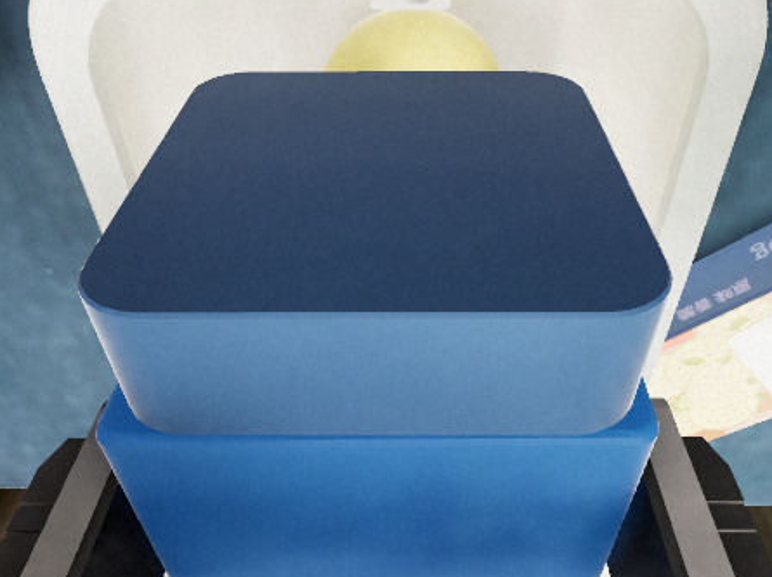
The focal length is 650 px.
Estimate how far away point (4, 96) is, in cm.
30.2
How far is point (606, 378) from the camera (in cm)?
6.7
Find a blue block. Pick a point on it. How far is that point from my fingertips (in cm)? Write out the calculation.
Where the fingertips would meet: pixel (387, 441), depth ~ 9.8 cm
Blue block: pixel (424, 317), depth ~ 6.1 cm
Ahead = object depth - fingertip depth = 6.1 - 9.8 = -3.7 cm
Right of the fingertips ~ 0.5 cm
Down from the fingertips ~ -1.7 cm
Straight-line distance = sqrt(ahead**2 + right**2 + down**2) = sqrt((-3.7)**2 + 0.5**2 + (-1.7)**2) = 4.1 cm
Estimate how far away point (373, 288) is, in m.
0.06
